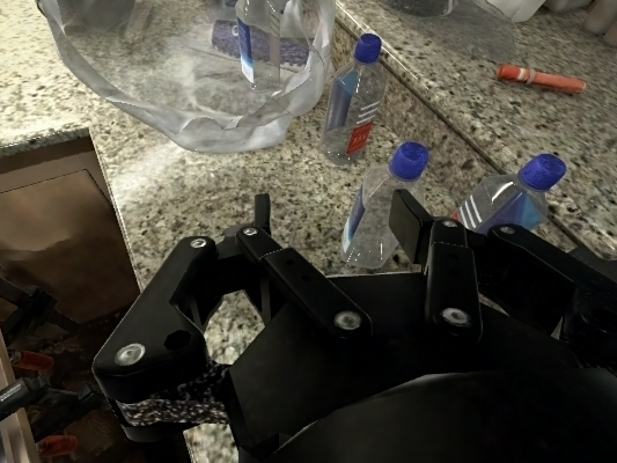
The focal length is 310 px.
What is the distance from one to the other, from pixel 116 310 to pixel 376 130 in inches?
39.83

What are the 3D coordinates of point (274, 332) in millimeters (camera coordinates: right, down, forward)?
(-9, 26, 77)

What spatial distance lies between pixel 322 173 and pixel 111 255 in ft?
2.12

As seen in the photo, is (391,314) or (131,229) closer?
(391,314)

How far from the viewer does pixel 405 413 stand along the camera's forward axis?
37mm

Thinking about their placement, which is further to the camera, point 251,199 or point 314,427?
point 251,199

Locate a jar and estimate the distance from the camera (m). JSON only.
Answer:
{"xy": [615, 37], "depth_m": 0.589}

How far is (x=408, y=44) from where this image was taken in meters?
0.53

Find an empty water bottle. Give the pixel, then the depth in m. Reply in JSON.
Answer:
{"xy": [357, 92], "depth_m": 0.415}

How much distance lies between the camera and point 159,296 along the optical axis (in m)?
0.08

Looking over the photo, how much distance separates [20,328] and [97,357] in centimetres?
50.1

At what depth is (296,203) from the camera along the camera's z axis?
0.47 metres

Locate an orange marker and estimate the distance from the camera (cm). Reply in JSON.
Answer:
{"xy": [555, 83], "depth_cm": 48.6}

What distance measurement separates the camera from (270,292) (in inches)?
3.80

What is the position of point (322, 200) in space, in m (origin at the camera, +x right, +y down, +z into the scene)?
(0.018, -0.045, 0.481)

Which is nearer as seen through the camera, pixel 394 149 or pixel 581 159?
pixel 581 159

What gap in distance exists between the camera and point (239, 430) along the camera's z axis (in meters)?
0.06

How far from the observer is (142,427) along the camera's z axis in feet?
0.23

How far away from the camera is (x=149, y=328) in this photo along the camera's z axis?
7.4 cm

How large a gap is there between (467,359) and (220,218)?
1.337 feet
